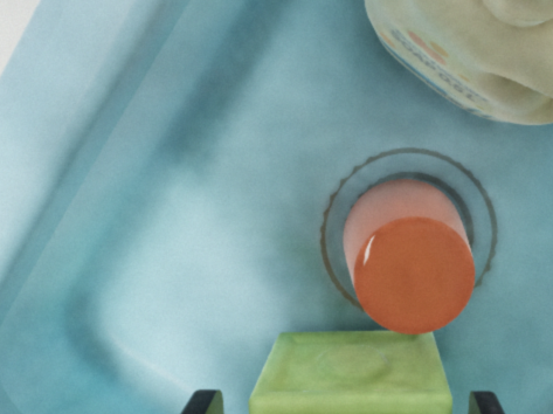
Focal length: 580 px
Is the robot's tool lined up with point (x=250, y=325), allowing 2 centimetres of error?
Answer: No.
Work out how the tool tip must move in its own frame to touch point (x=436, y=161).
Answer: 2.9 centimetres to the right, 6.7 centimetres up and 4.2 centimetres forward.
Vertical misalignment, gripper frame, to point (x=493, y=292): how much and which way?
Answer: 2.3 centimetres up.
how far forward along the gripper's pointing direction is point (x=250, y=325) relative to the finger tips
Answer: About 3.9 centimetres.
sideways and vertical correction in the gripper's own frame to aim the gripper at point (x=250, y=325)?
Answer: 3.4 centimetres to the left and 1.1 centimetres up.
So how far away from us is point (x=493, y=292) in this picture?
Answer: About 20.0 centimetres.
